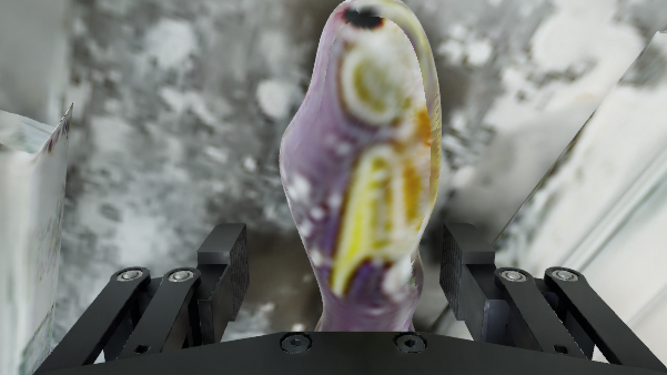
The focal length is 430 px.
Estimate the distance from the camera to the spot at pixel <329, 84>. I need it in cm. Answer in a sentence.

Seen from the camera, the spot at pixel <329, 84> lies at a depth of 7.6 cm.

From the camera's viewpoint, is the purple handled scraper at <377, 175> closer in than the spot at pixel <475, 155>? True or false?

true

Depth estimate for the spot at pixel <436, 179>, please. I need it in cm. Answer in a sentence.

From the lens, the spot at pixel <436, 179> is about 8.8 cm away.

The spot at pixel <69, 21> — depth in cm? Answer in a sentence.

The spot at pixel <69, 21> sits 9.3 cm from the camera.

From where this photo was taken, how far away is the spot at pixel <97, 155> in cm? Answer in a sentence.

The spot at pixel <97, 155> appears at a camera distance of 10.8 cm.

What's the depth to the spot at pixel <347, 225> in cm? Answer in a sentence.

The distance between the lens and the spot at pixel <347, 225> is 8.9 cm.

